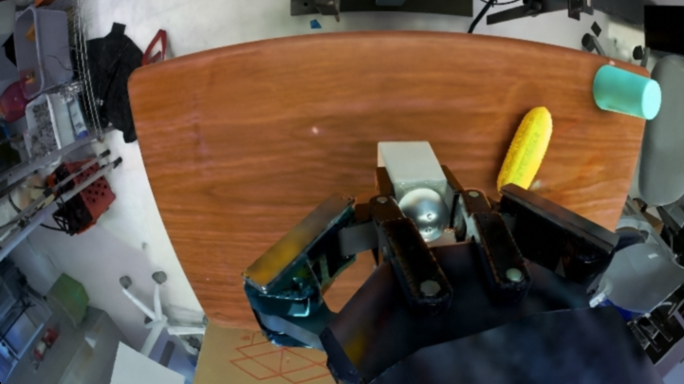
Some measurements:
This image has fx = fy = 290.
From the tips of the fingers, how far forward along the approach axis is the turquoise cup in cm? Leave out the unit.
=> 2.4
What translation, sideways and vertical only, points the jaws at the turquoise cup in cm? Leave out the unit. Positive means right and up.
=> (22.0, 6.3)
